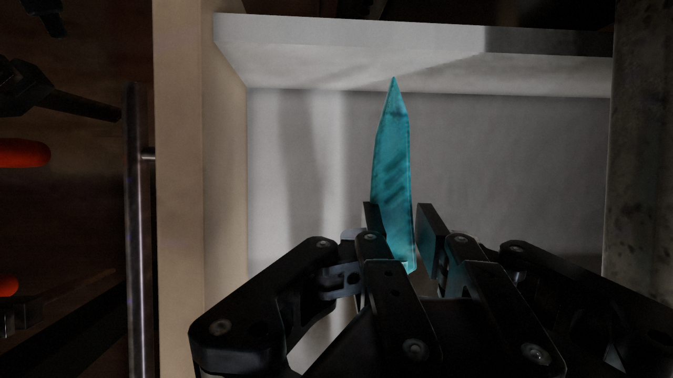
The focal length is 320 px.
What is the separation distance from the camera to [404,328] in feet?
0.244

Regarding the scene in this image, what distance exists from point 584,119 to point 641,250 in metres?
0.161

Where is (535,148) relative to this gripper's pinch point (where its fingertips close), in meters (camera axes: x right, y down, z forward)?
(0.114, -0.045, 0.066)

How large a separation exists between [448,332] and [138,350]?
0.550 ft

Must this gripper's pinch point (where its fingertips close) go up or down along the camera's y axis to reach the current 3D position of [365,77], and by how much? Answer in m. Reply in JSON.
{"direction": "up", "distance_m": 0.082}

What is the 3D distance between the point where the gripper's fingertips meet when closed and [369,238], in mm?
51

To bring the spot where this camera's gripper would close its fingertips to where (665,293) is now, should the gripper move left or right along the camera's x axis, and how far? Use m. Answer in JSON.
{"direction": "right", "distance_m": 0.080}

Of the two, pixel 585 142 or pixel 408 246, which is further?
pixel 585 142

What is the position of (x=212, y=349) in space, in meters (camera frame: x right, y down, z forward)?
(-0.029, 0.037, 0.075)

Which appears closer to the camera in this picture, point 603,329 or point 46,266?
point 603,329

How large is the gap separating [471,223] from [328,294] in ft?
0.502

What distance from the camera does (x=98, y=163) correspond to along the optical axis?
2.961 feet

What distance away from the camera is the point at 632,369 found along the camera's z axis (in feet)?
0.262

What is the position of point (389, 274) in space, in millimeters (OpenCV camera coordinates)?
(16, 26, 96)

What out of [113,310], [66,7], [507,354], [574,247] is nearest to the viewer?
[507,354]

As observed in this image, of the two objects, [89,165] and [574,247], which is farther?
[89,165]

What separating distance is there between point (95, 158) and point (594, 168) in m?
1.088

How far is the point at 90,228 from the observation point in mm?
911

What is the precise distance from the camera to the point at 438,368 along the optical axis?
0.066m

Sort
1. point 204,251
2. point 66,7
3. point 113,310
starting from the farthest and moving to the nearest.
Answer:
point 66,7 → point 113,310 → point 204,251

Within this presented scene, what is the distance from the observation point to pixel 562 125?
0.776 feet

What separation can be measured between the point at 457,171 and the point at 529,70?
78 millimetres

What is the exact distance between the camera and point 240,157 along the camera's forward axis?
0.642 feet

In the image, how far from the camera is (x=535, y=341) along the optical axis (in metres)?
0.072

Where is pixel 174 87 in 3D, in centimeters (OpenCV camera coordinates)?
(-6.2, -3.9, 12.3)

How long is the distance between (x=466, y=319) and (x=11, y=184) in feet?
4.022

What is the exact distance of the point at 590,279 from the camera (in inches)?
3.96
